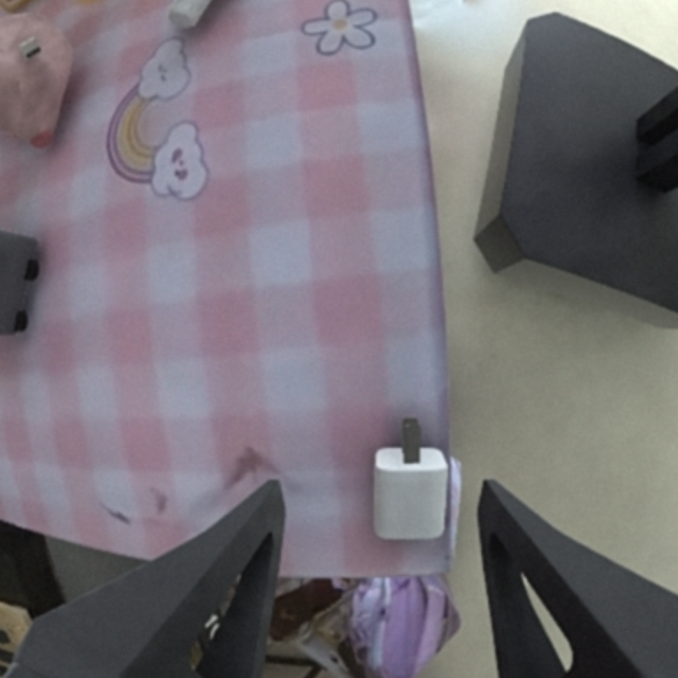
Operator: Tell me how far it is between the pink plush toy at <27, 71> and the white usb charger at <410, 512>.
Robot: 264 mm
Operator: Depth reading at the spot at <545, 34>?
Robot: 579 mm
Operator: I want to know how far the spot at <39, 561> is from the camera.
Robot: 206 mm
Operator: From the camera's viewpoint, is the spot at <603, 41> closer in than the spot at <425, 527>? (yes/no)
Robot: no
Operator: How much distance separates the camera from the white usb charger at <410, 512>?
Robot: 130 mm
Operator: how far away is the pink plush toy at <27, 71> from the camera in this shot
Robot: 124 mm
